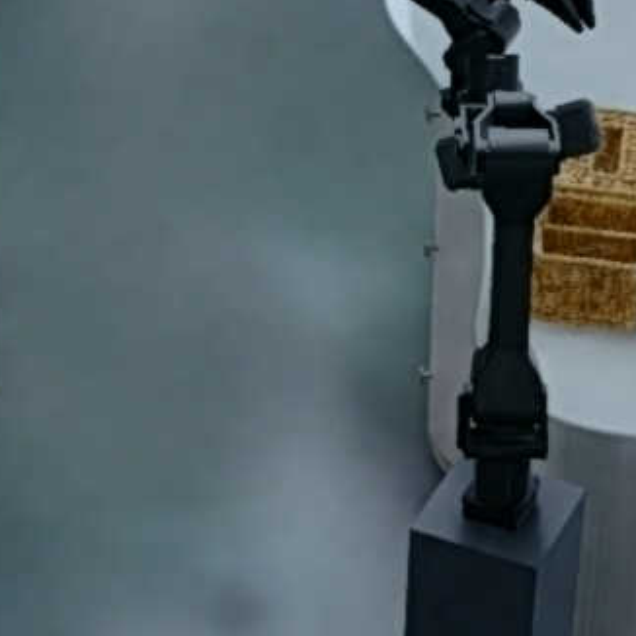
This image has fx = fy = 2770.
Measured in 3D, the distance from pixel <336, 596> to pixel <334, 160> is 3.7 feet.
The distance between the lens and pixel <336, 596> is 12.7 feet.
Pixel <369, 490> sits 13.3 feet from the camera.
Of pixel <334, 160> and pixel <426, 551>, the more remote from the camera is pixel <334, 160>.
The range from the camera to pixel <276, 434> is 13.7 feet.
